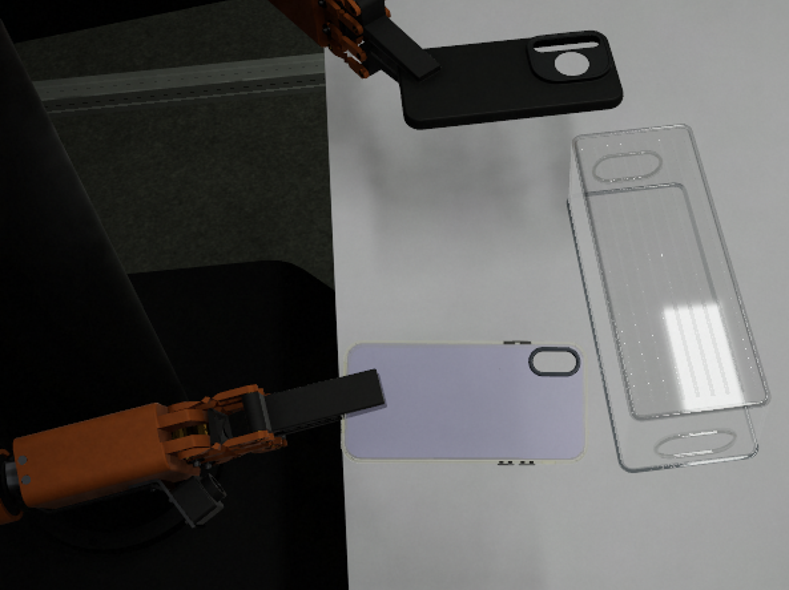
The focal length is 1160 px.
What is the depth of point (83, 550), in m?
1.078
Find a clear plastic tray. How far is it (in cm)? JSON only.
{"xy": [635, 225], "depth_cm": 84.4}
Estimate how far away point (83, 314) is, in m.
0.852
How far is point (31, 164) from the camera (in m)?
0.747
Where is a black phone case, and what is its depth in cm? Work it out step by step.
Position in the image: (526, 92)
Edge pixels: (400, 91), (615, 67)
Span in pixels = √((615 − 400)² + (91 − 67)²) = 216 px
True span ≈ 16.5 cm
Depth = focal length × true span ÷ span in pixels = 1160 × 16.5 ÷ 216 = 88.6 cm
